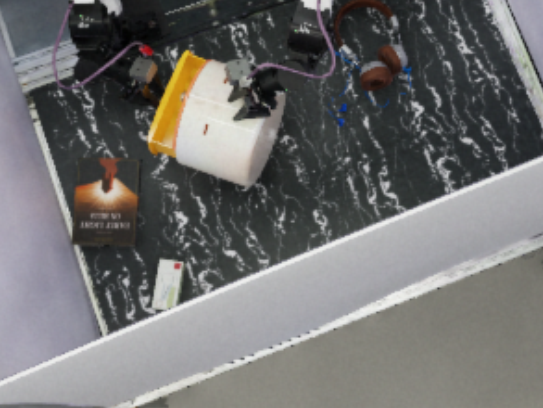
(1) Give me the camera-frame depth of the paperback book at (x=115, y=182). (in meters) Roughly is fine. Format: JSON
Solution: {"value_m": 2.2}
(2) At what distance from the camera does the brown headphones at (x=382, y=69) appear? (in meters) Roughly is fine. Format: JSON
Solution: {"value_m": 2.1}
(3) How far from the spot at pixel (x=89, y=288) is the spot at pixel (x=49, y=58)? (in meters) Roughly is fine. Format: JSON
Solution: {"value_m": 0.6}
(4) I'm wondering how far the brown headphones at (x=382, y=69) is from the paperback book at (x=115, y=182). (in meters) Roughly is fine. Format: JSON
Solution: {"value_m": 0.7}
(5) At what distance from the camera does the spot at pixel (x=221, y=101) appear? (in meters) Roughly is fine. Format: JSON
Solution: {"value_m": 1.9}
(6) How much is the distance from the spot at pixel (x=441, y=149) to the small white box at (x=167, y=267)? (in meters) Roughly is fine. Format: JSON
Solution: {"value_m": 0.7}
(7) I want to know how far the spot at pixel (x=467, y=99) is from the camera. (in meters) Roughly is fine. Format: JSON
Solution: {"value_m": 2.2}
